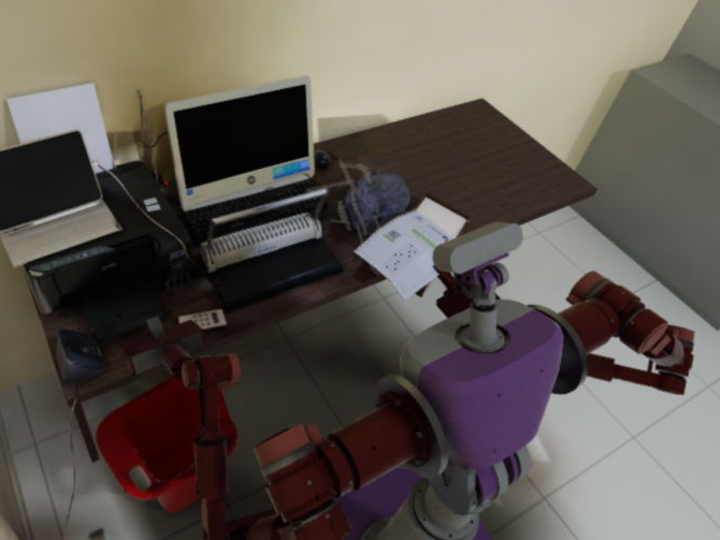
Query: Report the point-to-point distance between the dark wedge-shaped electronic gadget located at [73, 366] and the white printed paper located at [402, 247]. Give it in metres. No need to be exact.
Result: about 0.9 metres
Query: how about the surface at [30, 164], is it farther than 0.69 metres from the camera
Reply YES or NO.
Result: YES
Query: Does the dark wedge-shaped electronic gadget located at [73, 366] or the white printed paper located at [402, 247] sit farther from the camera?
Result: the white printed paper
Query: How far do you reckon the black printer located at [141, 254] is from the surface at [658, 205] in metres? No need to be exact.
Result: about 2.5 metres
Query: Compute the depth of the surface at [673, 158] in camera coordinates. Give it in metres. No need to be exact.
Result: about 2.8 metres
Query: What is the distance between the camera and the black printer located at [141, 254] in metres? No need to be exact.
Result: about 1.5 metres
Query: Do you think the surface at [658, 205] or the surface at [563, 362] is closer to the camera?
Result: the surface at [563, 362]
